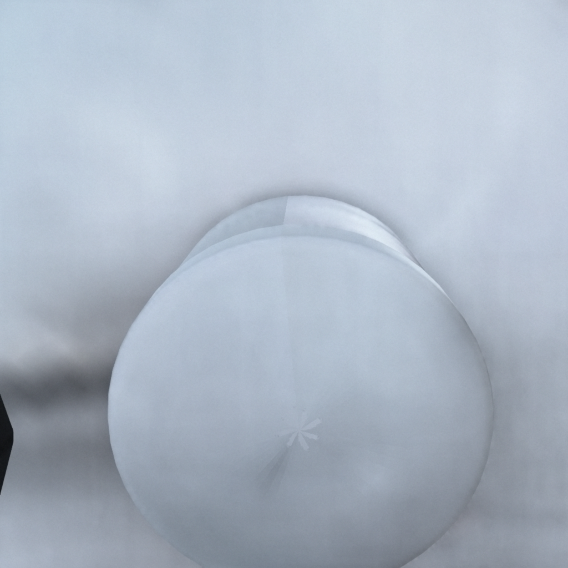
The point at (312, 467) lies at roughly 107 mm from the camera.
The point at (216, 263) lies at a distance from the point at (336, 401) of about 28 mm.
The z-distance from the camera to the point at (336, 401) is 104 mm.
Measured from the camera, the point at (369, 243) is 103 mm away.
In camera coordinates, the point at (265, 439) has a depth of 106 mm.
